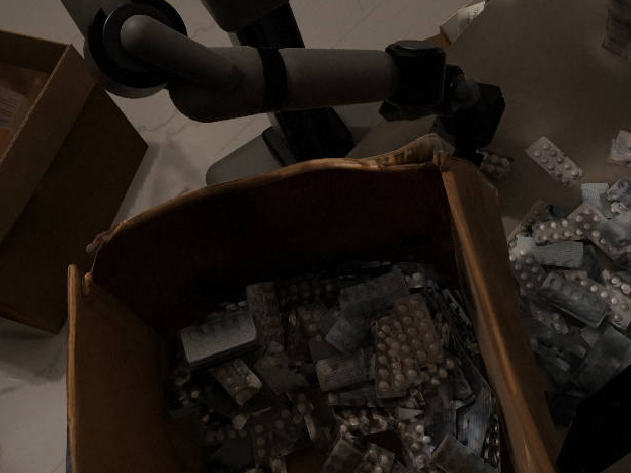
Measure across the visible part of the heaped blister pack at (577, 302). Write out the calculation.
Real size ≈ 8.0 cm
Edges: (543, 282), (603, 317)
Size in the image = √((603 − 543)² + (317 − 282)²) = 69 px
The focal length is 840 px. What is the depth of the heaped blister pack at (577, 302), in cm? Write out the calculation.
Distance = focal length × real size ÷ size in the image = 840 × 8.0 ÷ 69 = 97.4 cm
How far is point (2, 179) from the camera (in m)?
1.666
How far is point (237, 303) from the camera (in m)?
0.953
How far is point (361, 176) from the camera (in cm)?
81.7
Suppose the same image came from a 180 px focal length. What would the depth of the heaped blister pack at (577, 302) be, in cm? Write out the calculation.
Distance = focal length × real size ÷ size in the image = 180 × 8.0 ÷ 69 = 20.9 cm
